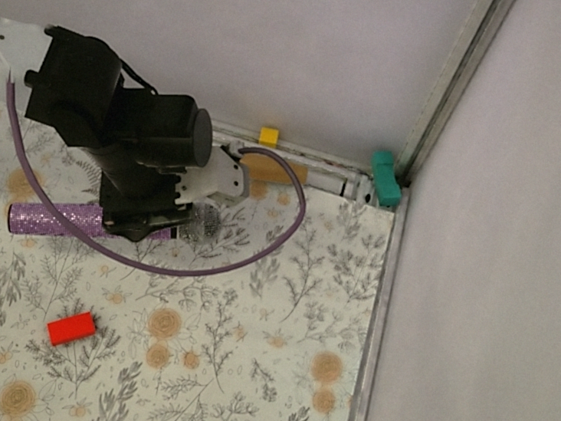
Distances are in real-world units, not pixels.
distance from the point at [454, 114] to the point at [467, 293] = 35.7 cm
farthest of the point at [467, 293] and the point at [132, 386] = The point at [132, 386]
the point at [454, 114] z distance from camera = 92.9 cm
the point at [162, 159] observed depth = 70.4 cm
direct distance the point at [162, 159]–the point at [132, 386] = 31.1 cm
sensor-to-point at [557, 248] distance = 45.6 cm
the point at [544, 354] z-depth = 42.9 cm
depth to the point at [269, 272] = 97.0 cm
